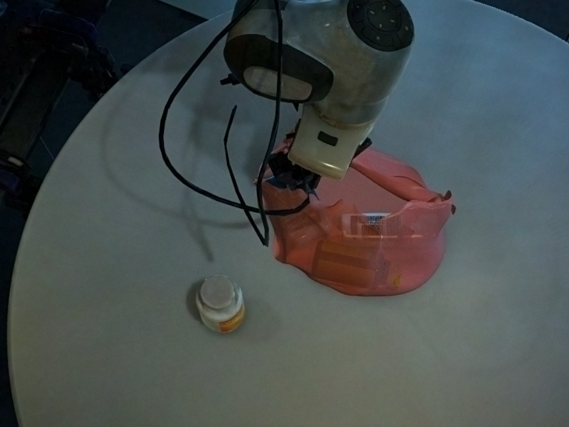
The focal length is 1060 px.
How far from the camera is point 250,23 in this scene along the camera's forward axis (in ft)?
3.33

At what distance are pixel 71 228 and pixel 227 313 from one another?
257mm

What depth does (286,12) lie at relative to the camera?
101.1 centimetres

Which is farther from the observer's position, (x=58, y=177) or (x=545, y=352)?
(x=58, y=177)

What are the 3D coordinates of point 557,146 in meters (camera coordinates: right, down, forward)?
(0.356, -0.088, 1.389)

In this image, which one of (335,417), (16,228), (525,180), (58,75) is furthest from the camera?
(16,228)

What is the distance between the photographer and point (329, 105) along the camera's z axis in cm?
107.9

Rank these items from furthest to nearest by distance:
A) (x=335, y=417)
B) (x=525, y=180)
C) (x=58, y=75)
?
(x=58, y=75), (x=525, y=180), (x=335, y=417)

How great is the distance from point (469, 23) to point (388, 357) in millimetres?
480

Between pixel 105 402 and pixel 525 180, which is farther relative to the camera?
pixel 525 180

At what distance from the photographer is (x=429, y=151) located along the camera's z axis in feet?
4.56

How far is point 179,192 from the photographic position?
1376 mm

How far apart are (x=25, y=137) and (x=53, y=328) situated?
30.3cm

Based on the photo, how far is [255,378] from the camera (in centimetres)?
129.1

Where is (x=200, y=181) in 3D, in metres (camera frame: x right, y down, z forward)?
(-0.110, -0.042, 1.381)

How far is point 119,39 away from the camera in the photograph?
2.65 meters

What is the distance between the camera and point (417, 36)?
1448 mm

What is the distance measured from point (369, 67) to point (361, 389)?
450 millimetres

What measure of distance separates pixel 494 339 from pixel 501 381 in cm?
5.2

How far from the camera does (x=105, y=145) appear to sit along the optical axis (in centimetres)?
140.1

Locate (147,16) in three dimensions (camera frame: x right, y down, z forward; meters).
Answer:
(-0.345, -0.497, 2.669)

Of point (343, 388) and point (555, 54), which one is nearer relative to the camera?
point (343, 388)

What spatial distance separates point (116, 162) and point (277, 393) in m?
0.37
